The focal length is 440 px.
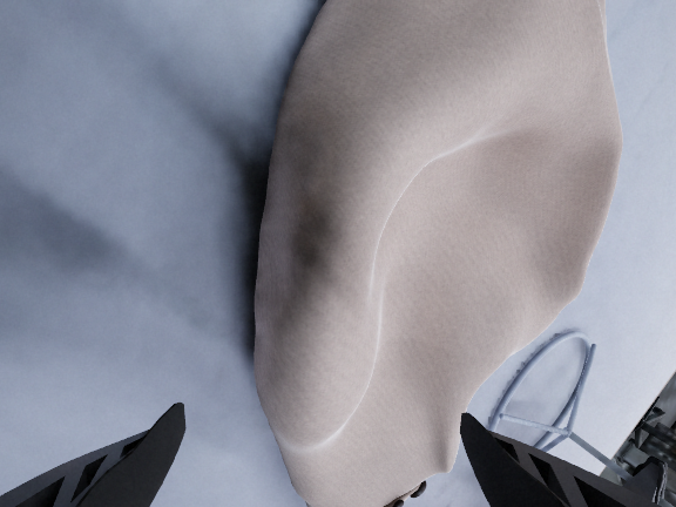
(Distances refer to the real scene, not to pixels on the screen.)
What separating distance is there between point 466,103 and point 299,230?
2.31 inches

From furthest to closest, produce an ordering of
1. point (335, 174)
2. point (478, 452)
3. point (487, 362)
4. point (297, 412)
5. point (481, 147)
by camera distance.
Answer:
1. point (487, 362)
2. point (481, 147)
3. point (297, 412)
4. point (335, 174)
5. point (478, 452)

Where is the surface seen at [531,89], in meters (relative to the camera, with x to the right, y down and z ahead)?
(0.059, -0.050, 0.139)

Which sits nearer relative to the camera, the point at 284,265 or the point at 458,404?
the point at 284,265

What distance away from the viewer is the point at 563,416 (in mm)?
427

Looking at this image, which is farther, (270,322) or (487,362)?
(487,362)

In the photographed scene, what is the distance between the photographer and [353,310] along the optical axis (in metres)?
0.128

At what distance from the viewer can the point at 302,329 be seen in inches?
4.86

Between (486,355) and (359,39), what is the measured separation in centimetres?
14.9

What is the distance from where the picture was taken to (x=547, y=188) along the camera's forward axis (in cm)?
20.1

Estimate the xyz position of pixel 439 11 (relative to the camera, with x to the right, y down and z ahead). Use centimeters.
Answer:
(2.9, -6.9, 12.7)

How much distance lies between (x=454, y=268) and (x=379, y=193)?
0.304ft

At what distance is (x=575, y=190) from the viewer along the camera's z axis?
0.199m

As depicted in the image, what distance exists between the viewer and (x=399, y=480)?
0.778 ft

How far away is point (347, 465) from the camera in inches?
8.22

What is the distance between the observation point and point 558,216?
0.211 m

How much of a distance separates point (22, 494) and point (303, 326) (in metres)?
0.071
